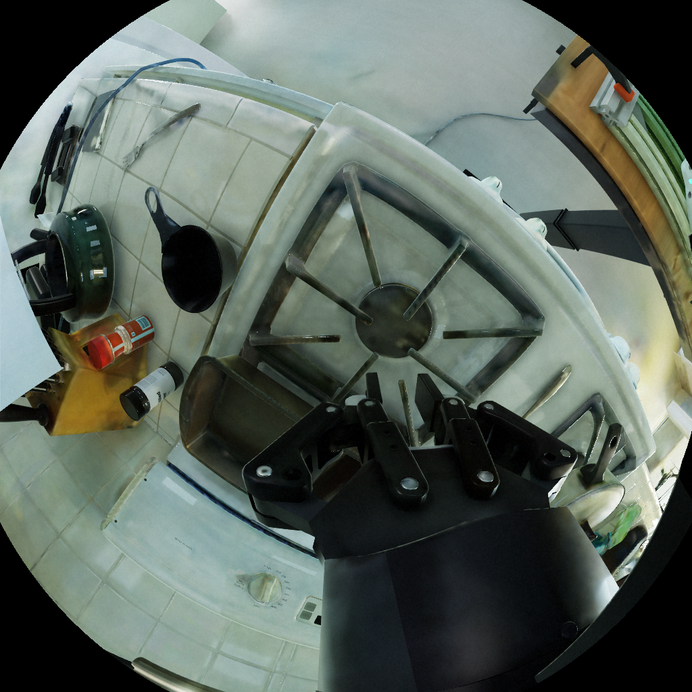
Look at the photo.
Centering the tool tip on the burner grate seen at (x=290, y=267) calls for a sideways translation of 9 cm left.
In the plane at right angles to the fingers, the tool must move to align with the dark green pot seen at (x=89, y=258) by 41 cm left and 12 cm up.
Of the spot at (x=377, y=333) and the spot at (x=236, y=76), the one with less distance to the fingertips is the spot at (x=377, y=333).
Seen from the camera, the burner grate seen at (x=290, y=267) lies at a depth of 24 cm.
